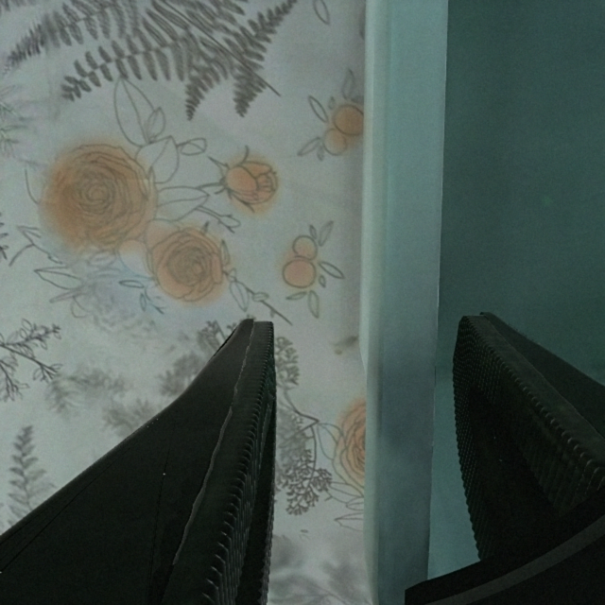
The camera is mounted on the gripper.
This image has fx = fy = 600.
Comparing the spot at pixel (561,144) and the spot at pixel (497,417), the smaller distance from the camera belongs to the spot at pixel (497,417).
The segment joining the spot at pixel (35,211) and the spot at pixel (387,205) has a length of 17.8 centimetres.
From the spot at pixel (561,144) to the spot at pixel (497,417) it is 17.1 centimetres.
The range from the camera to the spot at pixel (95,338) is 23.0 centimetres.
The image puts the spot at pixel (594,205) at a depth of 23.7 centimetres.
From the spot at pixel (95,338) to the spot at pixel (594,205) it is 20.2 centimetres.
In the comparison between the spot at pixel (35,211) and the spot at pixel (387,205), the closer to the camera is the spot at pixel (387,205).
